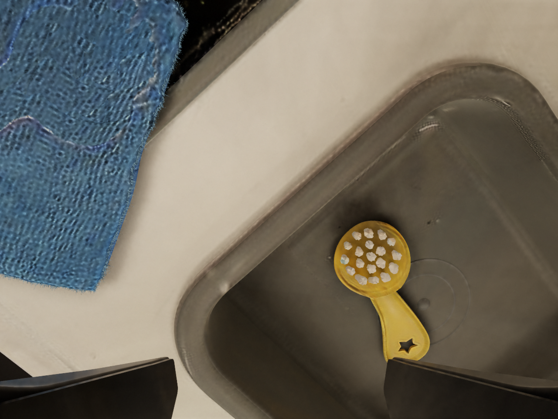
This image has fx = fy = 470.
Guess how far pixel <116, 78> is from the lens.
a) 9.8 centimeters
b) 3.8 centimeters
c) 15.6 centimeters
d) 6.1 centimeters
c
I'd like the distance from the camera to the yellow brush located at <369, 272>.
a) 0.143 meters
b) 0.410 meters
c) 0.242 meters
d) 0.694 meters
c
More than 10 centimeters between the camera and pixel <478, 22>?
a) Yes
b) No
a
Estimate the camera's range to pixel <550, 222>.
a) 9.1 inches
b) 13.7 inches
a
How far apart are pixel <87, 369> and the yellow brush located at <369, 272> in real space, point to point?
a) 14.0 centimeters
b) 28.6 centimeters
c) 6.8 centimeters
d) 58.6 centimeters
a
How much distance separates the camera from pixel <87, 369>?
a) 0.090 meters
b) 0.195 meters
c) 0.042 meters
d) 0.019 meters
b
